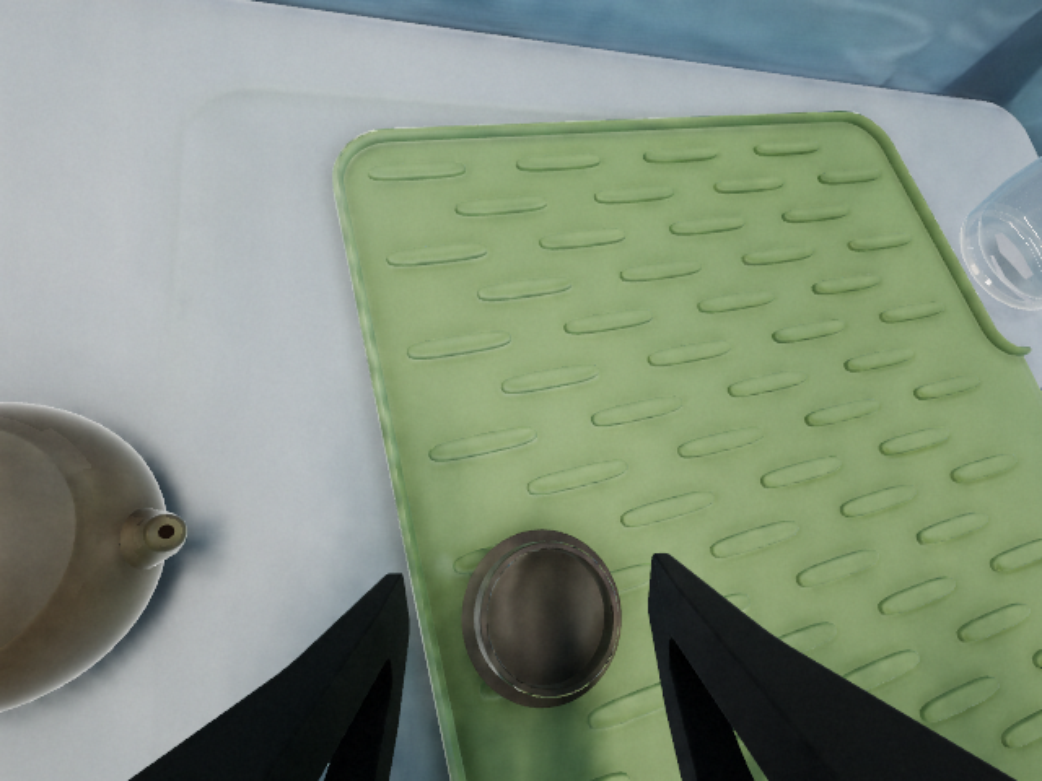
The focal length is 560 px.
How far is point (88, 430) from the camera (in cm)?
15.6
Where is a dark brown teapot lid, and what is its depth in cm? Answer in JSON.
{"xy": [520, 640], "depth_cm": 17.8}
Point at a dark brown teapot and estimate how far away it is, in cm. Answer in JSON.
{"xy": [121, 493], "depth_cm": 15.0}
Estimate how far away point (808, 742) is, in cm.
5.2
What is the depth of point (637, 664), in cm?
19.9
